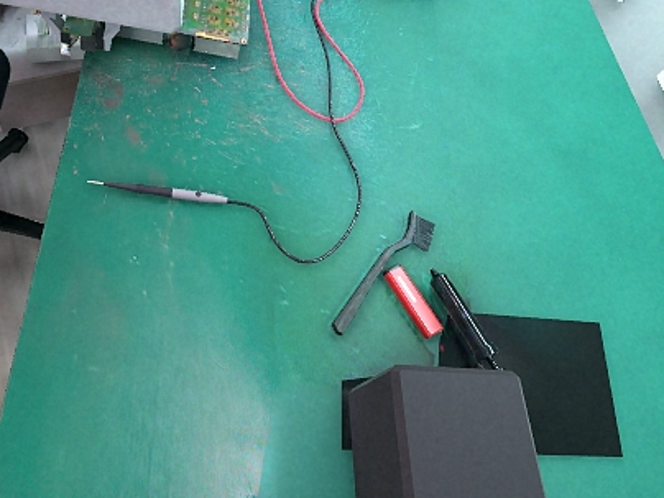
Tell me the distance between the camera and the multimeter probe at <129, 188>.
approximately 48.8 centimetres
Work out how much farther the spot at pixel <618, 204> lies from the camera than the spot at pixel <291, 477> does.
approximately 26.8 centimetres
The spot at pixel <291, 477> is how far from the multimeter probe at <129, 188>?
approximately 29.5 centimetres
The spot at pixel <347, 81> closer than 200 centimetres to the lens?
yes
Tell me the distance from the viewpoint to the spot at pixel <493, 319>.
approximately 56.1 centimetres
Find out if the spot at pixel <212, 194> is farther than 36 centimetres from the camera
yes
If you measured straight from the spot at pixel <431, 92> to the spot at pixel <212, 194> with a ruler, what would you get?
approximately 33.6 centimetres
